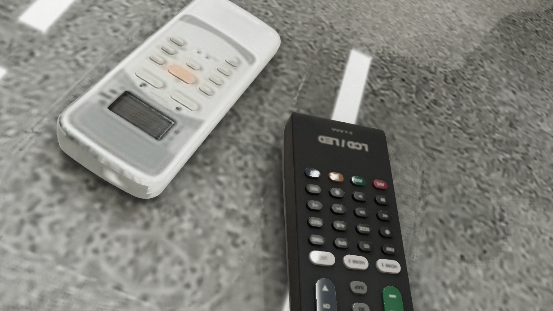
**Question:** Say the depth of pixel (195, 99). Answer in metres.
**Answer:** 0.254

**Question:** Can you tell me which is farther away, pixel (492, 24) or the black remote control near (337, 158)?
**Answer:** pixel (492, 24)

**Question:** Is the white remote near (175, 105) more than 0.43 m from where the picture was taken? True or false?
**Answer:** False

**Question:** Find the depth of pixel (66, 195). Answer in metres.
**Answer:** 0.224

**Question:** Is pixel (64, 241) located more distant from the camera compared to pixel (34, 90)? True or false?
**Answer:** False

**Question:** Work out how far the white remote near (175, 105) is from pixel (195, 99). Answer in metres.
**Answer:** 0.011

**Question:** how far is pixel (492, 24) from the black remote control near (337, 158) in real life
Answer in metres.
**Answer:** 0.244

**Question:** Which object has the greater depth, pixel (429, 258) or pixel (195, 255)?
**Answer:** pixel (429, 258)

